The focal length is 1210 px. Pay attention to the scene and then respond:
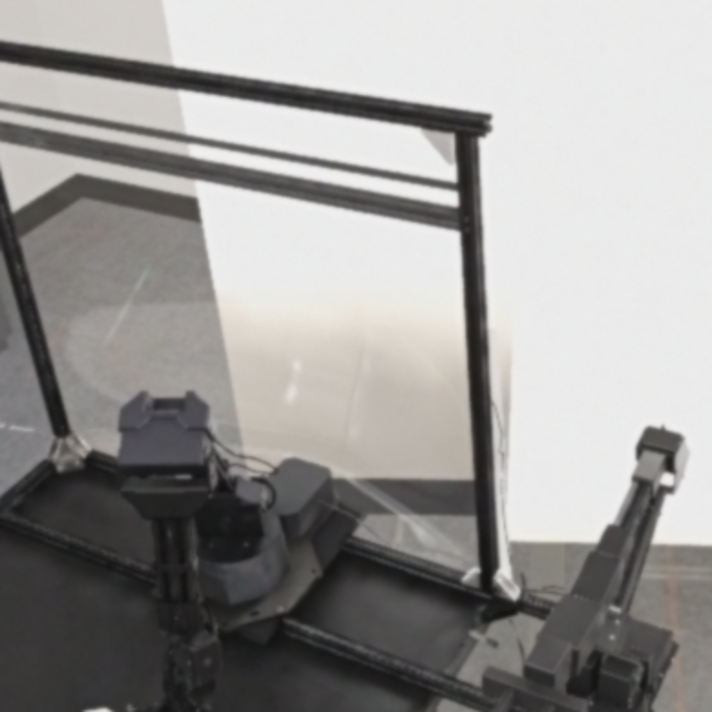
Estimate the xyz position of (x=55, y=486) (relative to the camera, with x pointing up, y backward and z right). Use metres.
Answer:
(-0.201, -1.861, -0.461)

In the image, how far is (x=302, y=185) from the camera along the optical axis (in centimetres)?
136.0

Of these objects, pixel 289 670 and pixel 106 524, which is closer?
pixel 289 670

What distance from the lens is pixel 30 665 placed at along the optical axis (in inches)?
61.41

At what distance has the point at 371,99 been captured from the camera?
4.160 ft

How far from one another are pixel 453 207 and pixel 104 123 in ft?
1.537

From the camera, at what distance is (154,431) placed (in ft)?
4.145

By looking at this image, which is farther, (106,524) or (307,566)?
(106,524)

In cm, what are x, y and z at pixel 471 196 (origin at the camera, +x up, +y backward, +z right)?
(16.5, -124.4, 12.0)

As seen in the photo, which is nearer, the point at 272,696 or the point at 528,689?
the point at 528,689

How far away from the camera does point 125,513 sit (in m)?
1.793

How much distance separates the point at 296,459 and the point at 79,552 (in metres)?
0.335

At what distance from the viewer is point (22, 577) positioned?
1.698 metres

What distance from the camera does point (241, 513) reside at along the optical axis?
60.83 inches

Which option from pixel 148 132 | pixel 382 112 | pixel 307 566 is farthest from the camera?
pixel 307 566

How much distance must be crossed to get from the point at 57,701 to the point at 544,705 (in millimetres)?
695

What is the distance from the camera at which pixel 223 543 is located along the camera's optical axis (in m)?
1.562

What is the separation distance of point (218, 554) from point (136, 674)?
0.183 metres

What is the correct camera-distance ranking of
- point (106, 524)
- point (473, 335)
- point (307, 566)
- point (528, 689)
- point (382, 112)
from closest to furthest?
1. point (528, 689)
2. point (382, 112)
3. point (473, 335)
4. point (307, 566)
5. point (106, 524)

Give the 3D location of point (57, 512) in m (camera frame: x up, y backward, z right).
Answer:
(-0.233, -1.810, -0.446)

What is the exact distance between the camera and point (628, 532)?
1.237m

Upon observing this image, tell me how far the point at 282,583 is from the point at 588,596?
0.526m

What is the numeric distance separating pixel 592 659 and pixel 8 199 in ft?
3.219
